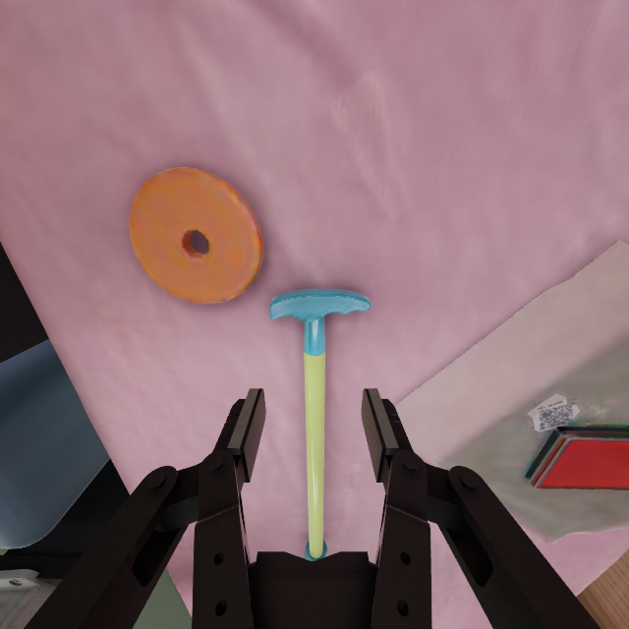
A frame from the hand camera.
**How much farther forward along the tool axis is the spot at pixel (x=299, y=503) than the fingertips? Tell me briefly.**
Close to 8.3 centimetres.

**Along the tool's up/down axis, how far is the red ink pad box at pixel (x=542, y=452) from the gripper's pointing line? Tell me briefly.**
13.1 centimetres down in the tool frame.

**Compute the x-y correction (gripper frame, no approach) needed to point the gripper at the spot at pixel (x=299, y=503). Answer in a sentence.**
The sideways and vertical offset from the gripper's axis to the spot at pixel (x=299, y=503) is 1.9 centimetres left and 25.0 centimetres down.

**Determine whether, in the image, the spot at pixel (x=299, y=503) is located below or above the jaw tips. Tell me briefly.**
In the image, the spot at pixel (x=299, y=503) is below the jaw tips.

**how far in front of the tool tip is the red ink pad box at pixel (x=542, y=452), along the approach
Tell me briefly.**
Looks like 6.7 centimetres.

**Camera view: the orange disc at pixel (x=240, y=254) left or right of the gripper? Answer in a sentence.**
It's left for the orange disc.

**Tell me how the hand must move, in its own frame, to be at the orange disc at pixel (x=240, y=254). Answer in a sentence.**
Move the gripper 5.0 centimetres left, 6.9 centimetres up and 6.9 centimetres forward.

